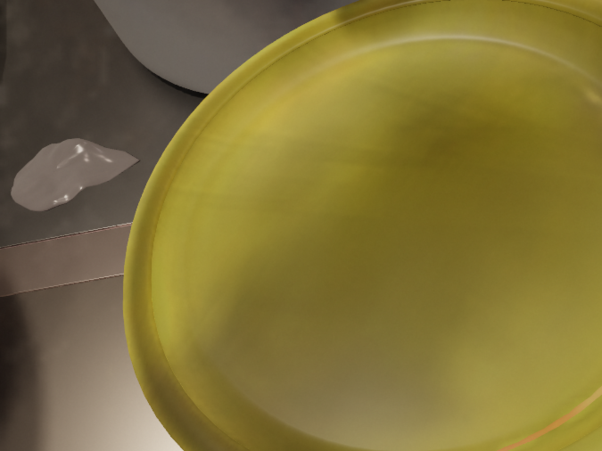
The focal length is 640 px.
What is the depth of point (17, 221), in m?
0.479
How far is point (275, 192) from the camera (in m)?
0.296
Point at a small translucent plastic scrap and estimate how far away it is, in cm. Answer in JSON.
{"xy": [53, 181], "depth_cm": 47.5}
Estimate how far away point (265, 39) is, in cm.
43.0
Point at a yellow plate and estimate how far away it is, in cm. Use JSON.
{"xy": [581, 407], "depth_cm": 21.4}
